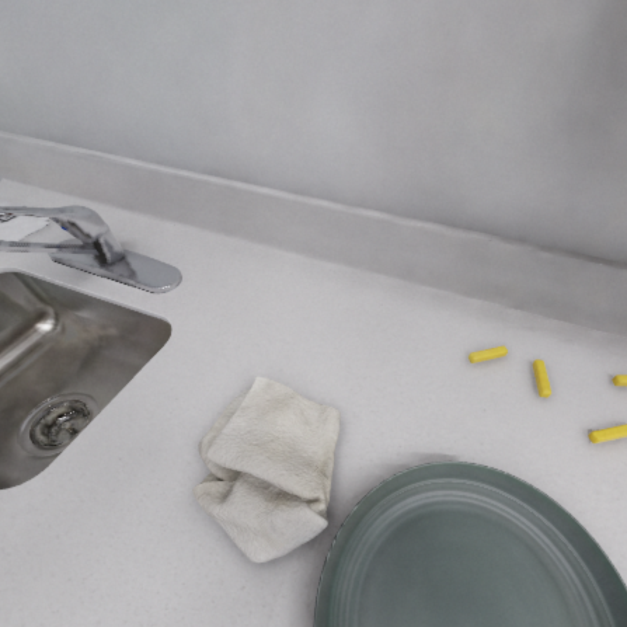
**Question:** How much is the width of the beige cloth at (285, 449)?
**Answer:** Looks like 131 mm.

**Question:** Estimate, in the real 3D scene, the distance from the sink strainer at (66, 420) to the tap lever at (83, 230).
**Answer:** It's about 324 mm.

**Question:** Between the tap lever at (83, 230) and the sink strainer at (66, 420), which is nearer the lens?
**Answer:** The tap lever is the nearer one.

